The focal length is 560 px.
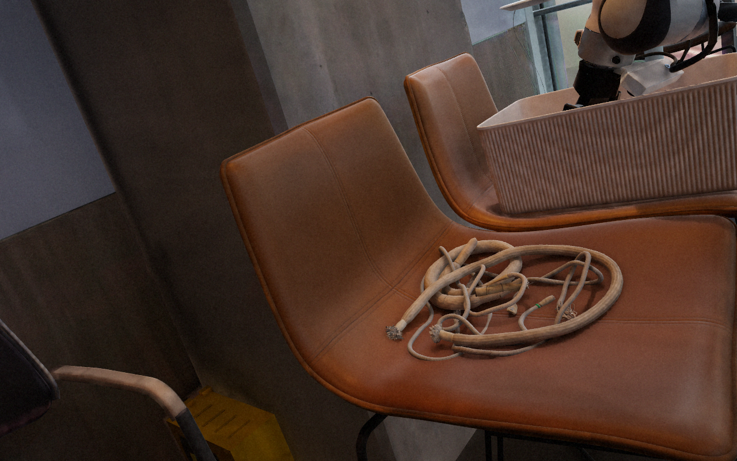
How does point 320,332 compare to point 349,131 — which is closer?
point 320,332

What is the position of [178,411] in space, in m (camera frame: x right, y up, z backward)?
(-0.304, -0.290, -0.894)

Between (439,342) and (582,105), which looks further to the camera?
(582,105)

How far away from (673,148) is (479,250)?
0.306m

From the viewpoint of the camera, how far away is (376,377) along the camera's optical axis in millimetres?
625

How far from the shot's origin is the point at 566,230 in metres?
0.832

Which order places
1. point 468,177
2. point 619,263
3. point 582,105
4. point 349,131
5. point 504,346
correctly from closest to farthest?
point 504,346 < point 619,263 < point 349,131 < point 582,105 < point 468,177

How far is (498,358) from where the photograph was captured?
2.030 feet

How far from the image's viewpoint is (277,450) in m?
1.392

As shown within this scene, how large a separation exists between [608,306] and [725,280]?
0.447ft

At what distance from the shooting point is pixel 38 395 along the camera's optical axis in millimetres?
1028

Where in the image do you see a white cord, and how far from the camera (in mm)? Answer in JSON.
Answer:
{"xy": [562, 312], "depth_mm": 653}

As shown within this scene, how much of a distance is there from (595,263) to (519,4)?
4.044 feet

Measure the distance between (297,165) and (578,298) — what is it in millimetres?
393

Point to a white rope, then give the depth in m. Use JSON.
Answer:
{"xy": [610, 298], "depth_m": 0.665}

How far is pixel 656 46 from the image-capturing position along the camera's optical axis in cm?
76.3

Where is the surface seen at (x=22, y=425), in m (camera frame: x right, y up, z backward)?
(-0.630, -0.355, -1.015)

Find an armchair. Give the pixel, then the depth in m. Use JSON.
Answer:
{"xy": [18, 405], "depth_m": 1.008}

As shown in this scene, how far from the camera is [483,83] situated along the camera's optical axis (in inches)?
46.95

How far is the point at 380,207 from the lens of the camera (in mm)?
833
